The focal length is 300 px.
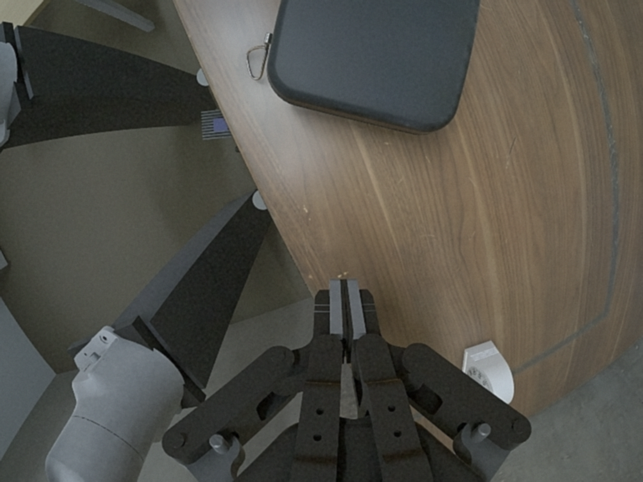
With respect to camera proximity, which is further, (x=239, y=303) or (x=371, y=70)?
(x=239, y=303)

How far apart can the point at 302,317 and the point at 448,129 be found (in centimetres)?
107.5

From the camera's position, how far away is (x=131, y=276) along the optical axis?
4.268ft

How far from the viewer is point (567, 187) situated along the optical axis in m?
0.297

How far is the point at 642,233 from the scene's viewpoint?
12.83 inches

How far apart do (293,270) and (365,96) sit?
1.137m

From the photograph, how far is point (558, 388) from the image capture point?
45.8 centimetres

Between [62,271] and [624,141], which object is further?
[62,271]

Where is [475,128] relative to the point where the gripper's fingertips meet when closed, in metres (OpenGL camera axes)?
(0.151, 0.149, -0.127)

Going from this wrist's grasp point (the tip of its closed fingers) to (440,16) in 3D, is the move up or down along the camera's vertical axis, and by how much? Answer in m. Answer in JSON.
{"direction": "up", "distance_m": 0.201}

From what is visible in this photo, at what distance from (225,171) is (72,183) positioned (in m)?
0.849

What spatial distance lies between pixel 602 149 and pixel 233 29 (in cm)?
48.6

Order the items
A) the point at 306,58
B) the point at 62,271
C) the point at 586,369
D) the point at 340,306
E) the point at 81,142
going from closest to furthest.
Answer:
the point at 340,306 → the point at 306,58 → the point at 586,369 → the point at 81,142 → the point at 62,271

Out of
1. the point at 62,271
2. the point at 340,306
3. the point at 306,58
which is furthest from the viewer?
the point at 62,271

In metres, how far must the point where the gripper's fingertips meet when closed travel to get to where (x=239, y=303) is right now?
1.302

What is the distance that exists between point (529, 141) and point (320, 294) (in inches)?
12.22

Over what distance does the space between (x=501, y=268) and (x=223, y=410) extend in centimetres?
36.4

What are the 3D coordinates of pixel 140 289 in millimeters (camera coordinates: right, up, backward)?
(-921, -245, -1328)

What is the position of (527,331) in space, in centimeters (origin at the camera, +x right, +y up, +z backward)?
(32.2, -14.2, -38.1)

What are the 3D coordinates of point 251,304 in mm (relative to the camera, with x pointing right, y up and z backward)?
(-327, -295, -1361)

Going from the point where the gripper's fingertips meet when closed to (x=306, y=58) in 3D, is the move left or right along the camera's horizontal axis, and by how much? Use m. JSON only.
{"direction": "left", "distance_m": 0.021}

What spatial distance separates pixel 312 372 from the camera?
0.326 feet

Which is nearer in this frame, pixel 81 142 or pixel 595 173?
pixel 595 173

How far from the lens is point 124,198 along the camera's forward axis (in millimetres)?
1155

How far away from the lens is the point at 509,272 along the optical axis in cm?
33.9

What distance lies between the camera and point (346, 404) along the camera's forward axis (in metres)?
0.765

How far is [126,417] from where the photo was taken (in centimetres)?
26.1
